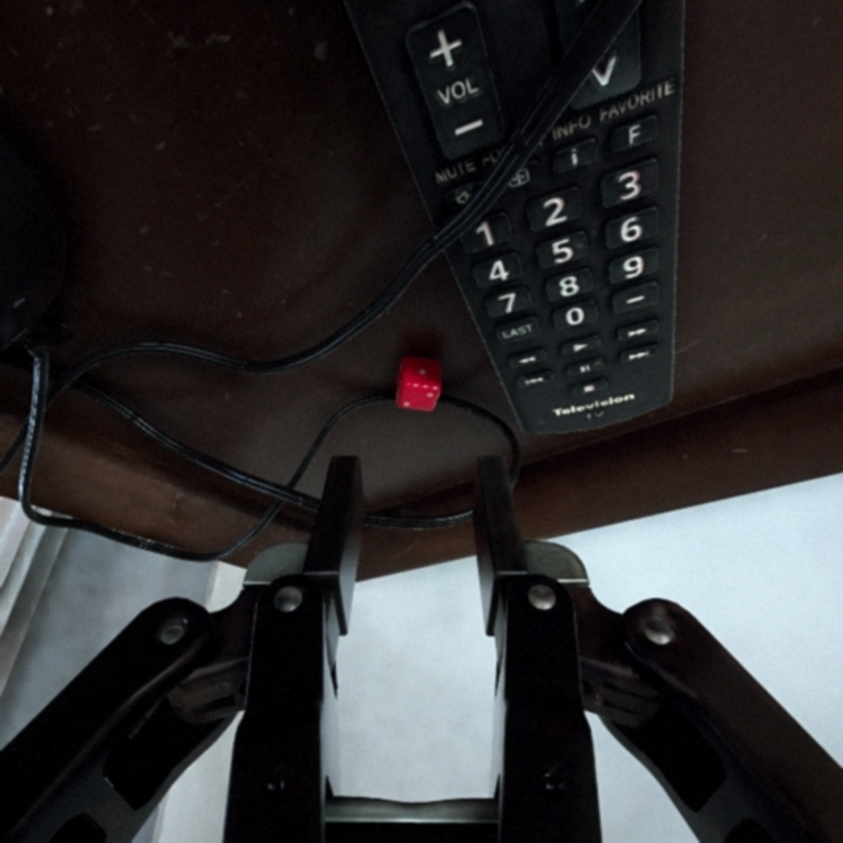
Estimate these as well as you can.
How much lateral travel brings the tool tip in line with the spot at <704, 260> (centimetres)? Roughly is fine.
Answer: 8 centimetres to the right or so.
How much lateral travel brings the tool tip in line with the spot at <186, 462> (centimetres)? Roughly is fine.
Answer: 11 centimetres to the left or so.
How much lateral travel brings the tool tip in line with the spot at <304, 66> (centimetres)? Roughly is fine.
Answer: 2 centimetres to the left or so.
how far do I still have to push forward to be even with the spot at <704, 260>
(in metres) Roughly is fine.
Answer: Approx. 0.05 metres.
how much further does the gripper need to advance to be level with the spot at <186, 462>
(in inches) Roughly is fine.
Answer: The spot at <186, 462>: 4 inches.
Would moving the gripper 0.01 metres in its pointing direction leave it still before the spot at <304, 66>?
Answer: Yep.
